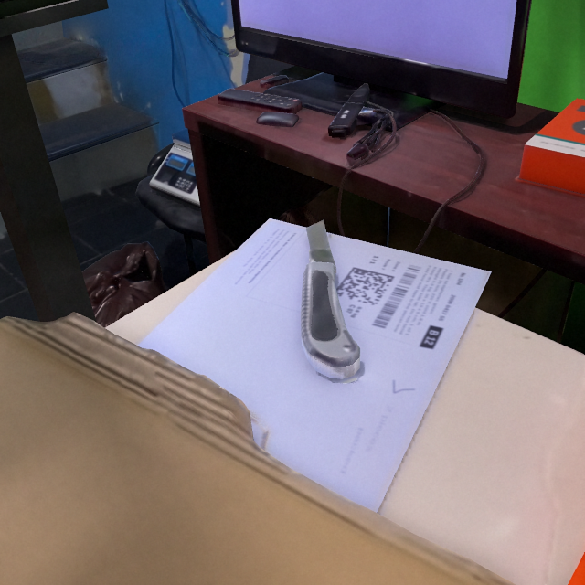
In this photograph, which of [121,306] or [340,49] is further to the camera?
[121,306]

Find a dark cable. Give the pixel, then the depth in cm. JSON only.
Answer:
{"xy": [440, 209], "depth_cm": 71.3}

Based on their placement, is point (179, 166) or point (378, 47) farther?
point (179, 166)

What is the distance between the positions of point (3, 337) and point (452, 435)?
331 mm

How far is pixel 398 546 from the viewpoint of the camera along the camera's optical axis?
334mm

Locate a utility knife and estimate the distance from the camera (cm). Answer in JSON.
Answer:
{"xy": [322, 354], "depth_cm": 44.4}

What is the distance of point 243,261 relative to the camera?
0.572 metres

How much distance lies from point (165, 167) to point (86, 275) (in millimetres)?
308

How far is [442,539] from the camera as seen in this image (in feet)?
1.140

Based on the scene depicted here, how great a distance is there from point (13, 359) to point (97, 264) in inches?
41.79

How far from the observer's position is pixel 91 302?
1380 mm

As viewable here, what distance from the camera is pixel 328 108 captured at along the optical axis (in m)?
0.944

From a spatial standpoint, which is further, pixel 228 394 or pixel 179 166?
pixel 179 166

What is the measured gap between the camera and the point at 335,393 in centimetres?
43.6

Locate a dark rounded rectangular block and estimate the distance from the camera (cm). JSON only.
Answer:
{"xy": [271, 121], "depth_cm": 92.0}

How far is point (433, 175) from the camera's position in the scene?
773mm

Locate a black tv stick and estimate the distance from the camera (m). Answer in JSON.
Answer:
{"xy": [349, 122], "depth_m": 0.873}

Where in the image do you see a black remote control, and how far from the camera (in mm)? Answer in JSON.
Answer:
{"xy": [233, 99], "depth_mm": 985}

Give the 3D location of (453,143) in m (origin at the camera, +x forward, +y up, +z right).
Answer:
(0.843, 0.193, 0.208)

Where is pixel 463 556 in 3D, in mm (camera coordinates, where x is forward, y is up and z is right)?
(339, -137, 89)

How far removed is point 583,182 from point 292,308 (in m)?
0.393

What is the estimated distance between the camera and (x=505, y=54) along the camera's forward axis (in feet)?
2.663
